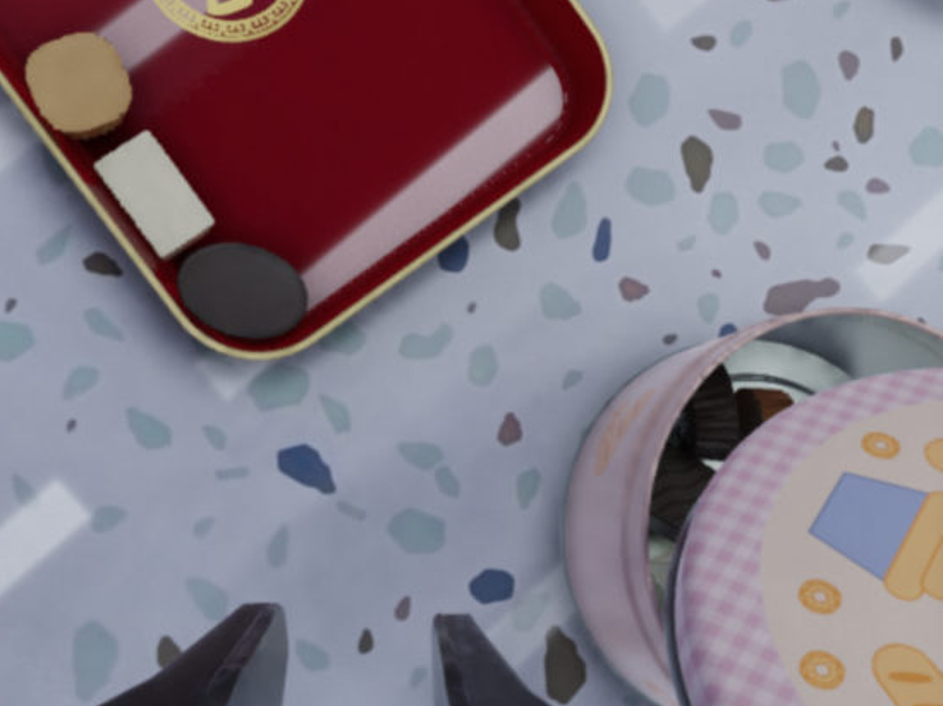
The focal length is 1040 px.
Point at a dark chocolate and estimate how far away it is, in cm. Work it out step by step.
Pixel: (241, 299)
Edges: (179, 290), (307, 290)
Span in pixels = 307 - 179 = 128 px
Physical span ~ 3.9 cm
Depth = focal length * physical span / span in pixels = 1040 * 3.9 / 128 = 31.7 cm
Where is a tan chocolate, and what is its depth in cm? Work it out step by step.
Pixel: (88, 73)
Edges: (34, 101), (126, 71)
Span in pixels = sqrt((126 - 34)**2 + (101 - 71)**2) = 97 px
Physical span ~ 2.9 cm
Depth = focal length * physical span / span in pixels = 1040 * 2.9 / 97 = 31.1 cm
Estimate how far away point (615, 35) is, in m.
0.365
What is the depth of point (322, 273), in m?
0.340
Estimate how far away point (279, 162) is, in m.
0.339
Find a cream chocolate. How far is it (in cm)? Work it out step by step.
Pixel: (162, 227)
Edges: (119, 146), (191, 243)
Span in pixels = sqrt((191 - 119)**2 + (243 - 146)**2) = 121 px
Physical span ~ 3.6 cm
Depth = focal length * physical span / span in pixels = 1040 * 3.6 / 121 = 30.9 cm
